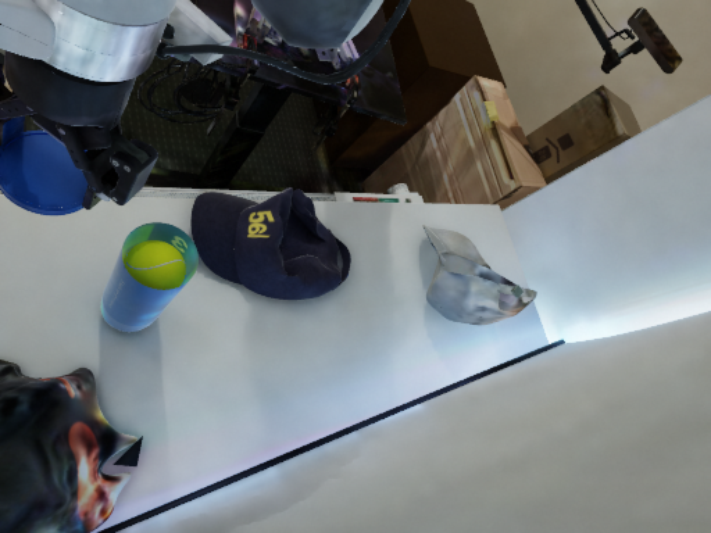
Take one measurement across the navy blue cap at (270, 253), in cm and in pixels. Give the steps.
Physical size ~ 16.0 cm
Endpoints: (268, 198), (273, 298)
Apparent size = sqrt((273 - 268)**2 + (298 - 198)**2) = 100 px
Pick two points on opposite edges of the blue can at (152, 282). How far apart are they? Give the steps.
Physical size ~ 7.6 cm
Endpoints: (119, 255), (172, 299)
Apparent size = sqrt((172 - 119)**2 + (299 - 255)**2) = 69 px
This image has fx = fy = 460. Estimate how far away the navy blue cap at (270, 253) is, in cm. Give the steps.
Depth = focal length * physical size / apparent size = 460 * 16.0 / 100 = 73.6 cm
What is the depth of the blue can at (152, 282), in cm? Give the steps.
Depth = focal length * physical size / apparent size = 460 * 7.6 / 69 = 50.7 cm
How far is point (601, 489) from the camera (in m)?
0.199
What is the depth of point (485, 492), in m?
0.237
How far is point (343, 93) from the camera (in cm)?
109.5
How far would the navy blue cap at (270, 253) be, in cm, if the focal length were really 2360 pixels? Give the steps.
Depth = focal length * physical size / apparent size = 2360 * 16.0 / 100 = 377.6 cm
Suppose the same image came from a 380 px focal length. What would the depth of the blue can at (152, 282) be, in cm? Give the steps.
Depth = focal length * physical size / apparent size = 380 * 7.6 / 69 = 41.9 cm
